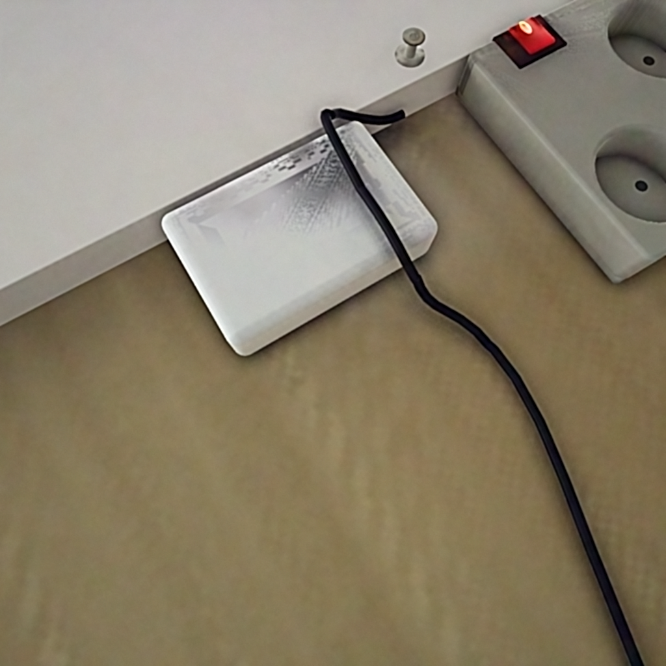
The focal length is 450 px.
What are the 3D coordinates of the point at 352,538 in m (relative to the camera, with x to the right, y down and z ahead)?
(0.006, 0.064, 0.139)

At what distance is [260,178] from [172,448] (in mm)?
95

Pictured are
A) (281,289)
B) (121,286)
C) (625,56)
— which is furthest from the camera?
(625,56)

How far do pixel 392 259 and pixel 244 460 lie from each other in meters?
0.08

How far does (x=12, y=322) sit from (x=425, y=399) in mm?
146

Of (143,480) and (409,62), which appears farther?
(409,62)

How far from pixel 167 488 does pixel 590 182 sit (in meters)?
0.17

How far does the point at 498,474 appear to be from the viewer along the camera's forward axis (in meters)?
0.15

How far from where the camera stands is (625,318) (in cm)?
16.2

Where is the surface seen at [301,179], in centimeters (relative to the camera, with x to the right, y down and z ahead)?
(-1.1, -5.2, 15.2)

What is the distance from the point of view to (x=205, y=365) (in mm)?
153

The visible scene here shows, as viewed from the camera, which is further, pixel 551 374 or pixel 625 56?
pixel 625 56

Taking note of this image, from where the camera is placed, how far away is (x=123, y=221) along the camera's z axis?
14.8 centimetres

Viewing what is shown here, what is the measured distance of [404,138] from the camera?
18.1cm

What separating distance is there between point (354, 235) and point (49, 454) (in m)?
0.12

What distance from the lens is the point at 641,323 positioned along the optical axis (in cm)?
16.1

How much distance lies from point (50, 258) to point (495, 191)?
161mm

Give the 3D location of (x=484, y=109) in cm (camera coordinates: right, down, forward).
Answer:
(6.0, -8.8, 17.6)

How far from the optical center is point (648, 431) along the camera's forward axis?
0.15 meters

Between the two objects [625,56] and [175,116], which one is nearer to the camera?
[175,116]

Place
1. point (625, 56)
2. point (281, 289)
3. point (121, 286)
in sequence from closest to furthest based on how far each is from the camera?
point (281, 289), point (121, 286), point (625, 56)

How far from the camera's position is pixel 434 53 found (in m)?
0.17

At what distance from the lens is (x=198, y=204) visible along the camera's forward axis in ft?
0.49
